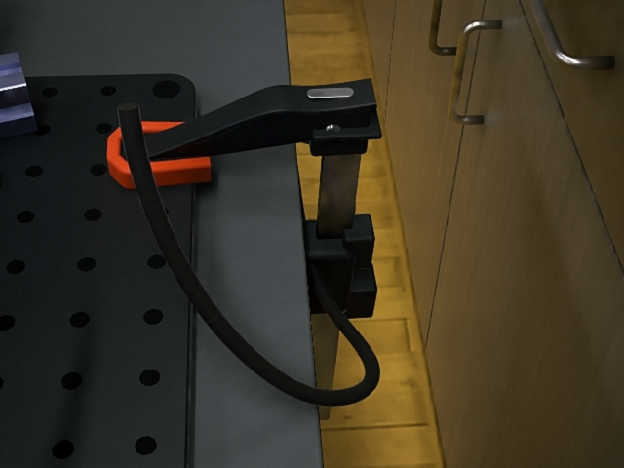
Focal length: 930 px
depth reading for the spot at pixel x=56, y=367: 12.1in
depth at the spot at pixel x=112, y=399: 11.8in
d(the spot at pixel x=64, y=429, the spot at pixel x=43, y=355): 1.2in
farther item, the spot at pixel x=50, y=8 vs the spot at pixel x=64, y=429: the spot at pixel x=50, y=8
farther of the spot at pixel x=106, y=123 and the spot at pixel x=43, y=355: the spot at pixel x=106, y=123
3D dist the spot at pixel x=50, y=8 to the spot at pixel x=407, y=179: 33.2in
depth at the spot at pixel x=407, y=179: 50.1in
